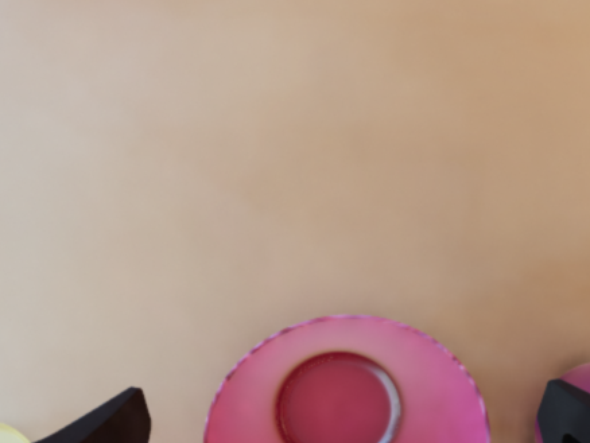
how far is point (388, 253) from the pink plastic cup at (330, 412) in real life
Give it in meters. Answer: approx 0.077 m
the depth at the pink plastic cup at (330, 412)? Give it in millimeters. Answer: Maybe 202 mm.
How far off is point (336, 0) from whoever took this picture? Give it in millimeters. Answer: It's about 256 mm away.
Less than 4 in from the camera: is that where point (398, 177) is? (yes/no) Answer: No.
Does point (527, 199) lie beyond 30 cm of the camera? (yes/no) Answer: No.
